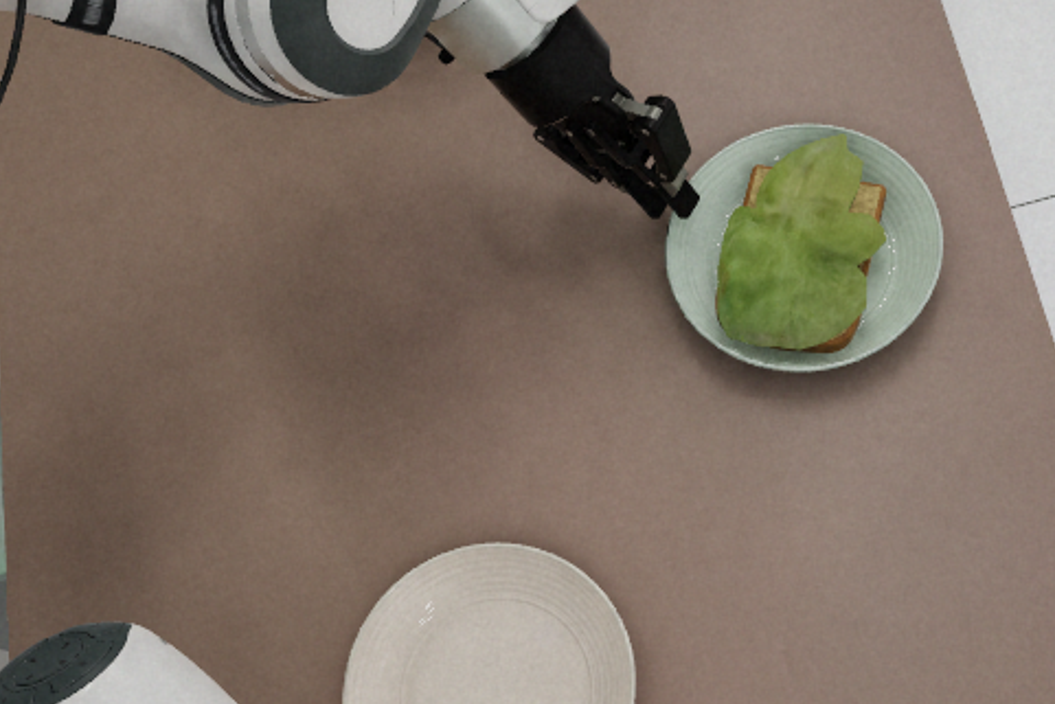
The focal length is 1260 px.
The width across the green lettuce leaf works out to 0.106 m.
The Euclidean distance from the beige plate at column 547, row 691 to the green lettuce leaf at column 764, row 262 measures 0.340 m.
